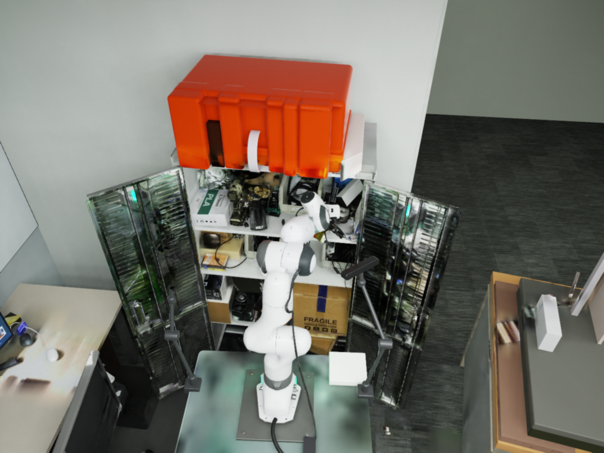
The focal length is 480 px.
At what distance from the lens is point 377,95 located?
7.811 feet

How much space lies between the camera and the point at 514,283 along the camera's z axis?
2777mm

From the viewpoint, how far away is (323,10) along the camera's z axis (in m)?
2.15

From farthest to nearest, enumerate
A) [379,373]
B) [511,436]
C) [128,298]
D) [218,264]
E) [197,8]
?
[379,373] → [218,264] → [128,298] → [197,8] → [511,436]

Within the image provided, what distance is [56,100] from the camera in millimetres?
2573

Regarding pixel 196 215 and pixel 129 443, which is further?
pixel 129 443

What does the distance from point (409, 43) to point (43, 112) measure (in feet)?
6.51

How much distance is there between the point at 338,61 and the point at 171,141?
1.03 meters

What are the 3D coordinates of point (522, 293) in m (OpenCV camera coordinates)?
(1.163, 0.353, 2.512)

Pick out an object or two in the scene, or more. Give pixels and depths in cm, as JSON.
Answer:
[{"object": "small white box", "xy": [340, 367], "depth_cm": 208.5}, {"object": "orange case", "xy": [240, 113], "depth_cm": 189.0}]

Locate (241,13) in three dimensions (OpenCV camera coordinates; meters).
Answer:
(-0.279, -0.981, 2.190)

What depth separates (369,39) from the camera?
7.252ft

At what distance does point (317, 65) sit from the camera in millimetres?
2092

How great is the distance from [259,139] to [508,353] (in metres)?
1.61

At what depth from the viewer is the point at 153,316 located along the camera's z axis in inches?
101.42

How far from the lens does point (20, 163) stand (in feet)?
9.43

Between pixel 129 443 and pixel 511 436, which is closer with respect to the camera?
pixel 511 436

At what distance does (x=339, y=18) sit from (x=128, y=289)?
5.401 feet
